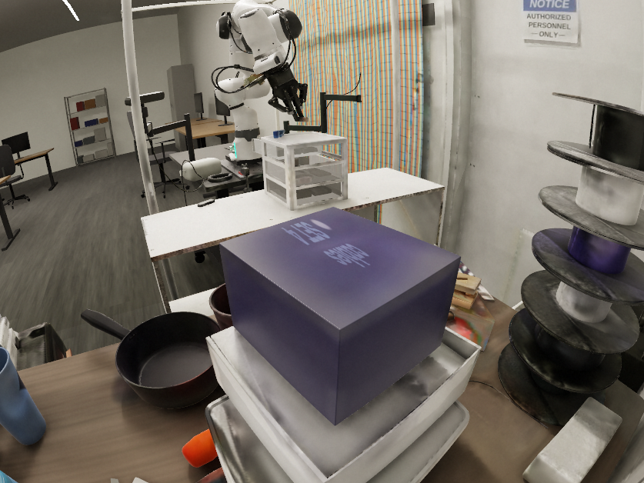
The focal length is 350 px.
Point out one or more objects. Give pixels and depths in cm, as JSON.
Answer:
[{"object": "black frying pan", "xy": [175, 377], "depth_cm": 47.3}, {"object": "purple box", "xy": [334, 320], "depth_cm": 22.3}, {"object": "spool", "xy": [532, 335], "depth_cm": 44.5}]

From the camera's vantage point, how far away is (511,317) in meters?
0.598

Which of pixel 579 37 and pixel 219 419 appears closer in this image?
pixel 219 419

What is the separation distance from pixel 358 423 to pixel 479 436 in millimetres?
220

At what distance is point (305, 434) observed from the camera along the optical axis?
0.268m

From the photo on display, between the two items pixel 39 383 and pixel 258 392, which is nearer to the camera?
pixel 258 392

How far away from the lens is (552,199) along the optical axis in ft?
1.240

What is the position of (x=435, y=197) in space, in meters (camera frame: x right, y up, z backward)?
(0.386, 0.152, -1.144)

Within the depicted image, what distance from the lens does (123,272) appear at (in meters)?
2.291

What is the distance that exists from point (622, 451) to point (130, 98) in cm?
149.9

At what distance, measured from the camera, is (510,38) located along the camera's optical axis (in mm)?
1268

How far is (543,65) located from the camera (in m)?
1.181

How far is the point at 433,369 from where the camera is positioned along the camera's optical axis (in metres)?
0.340

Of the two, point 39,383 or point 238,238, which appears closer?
point 238,238

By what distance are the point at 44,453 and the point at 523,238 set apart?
1865mm

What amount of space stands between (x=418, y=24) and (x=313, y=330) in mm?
1810

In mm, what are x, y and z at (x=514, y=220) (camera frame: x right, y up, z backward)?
(955, 112, -1556)

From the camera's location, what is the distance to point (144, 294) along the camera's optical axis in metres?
2.030
